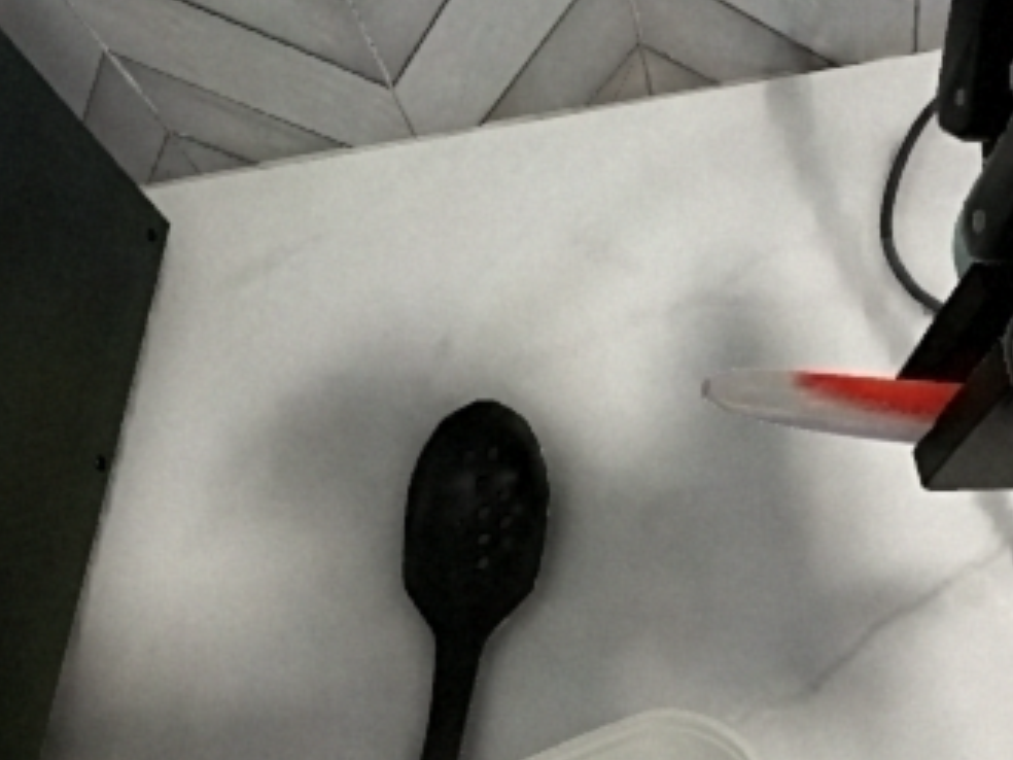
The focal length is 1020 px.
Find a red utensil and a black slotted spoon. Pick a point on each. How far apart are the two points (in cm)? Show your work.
Red utensil: at (804, 390), depth ≈ 16.0 cm
Black slotted spoon: at (443, 573), depth ≈ 46.5 cm
Difference in the image plane ≈ 13.6 cm
Depth difference = 46.5 - 16.0 = 30.5 cm
Straight-line distance = √(difference in the image plane² + depth difference²) = √(13.6² + 30.5²) = 33.4 cm
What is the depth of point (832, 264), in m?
0.51
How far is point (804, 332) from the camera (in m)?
0.49
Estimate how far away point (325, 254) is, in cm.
60.2
